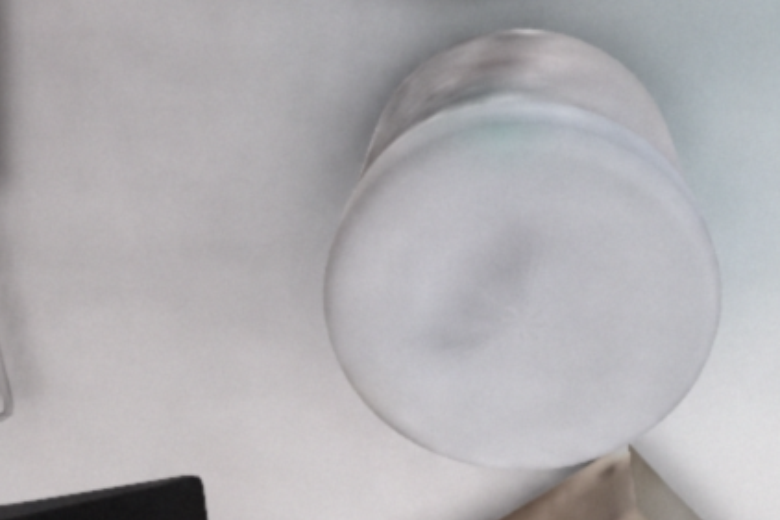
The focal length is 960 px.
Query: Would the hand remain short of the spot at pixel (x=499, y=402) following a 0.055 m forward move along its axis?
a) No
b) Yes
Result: a
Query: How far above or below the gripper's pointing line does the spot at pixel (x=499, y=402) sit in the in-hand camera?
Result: up: 0.005 m
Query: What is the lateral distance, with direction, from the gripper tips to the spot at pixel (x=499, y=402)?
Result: left: 0.006 m
